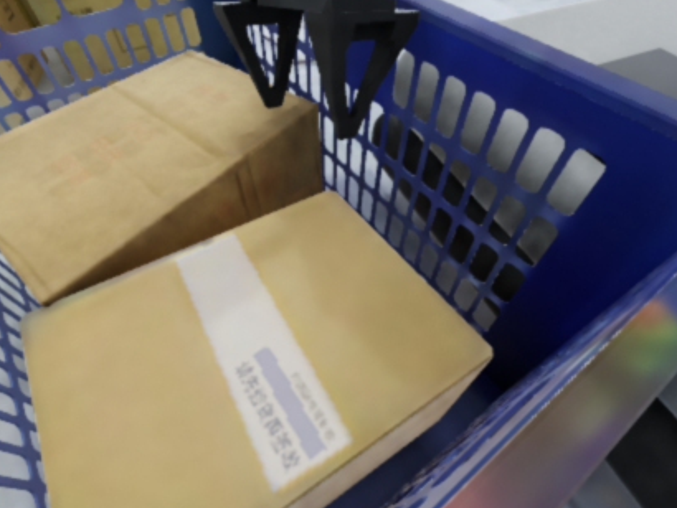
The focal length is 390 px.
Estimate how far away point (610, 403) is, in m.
0.09
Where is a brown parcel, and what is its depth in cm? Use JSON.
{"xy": [222, 456], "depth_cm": 18.5}
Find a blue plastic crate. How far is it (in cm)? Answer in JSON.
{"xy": [664, 221], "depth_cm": 17.0}
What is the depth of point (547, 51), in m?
0.19
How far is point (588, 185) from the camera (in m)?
0.24
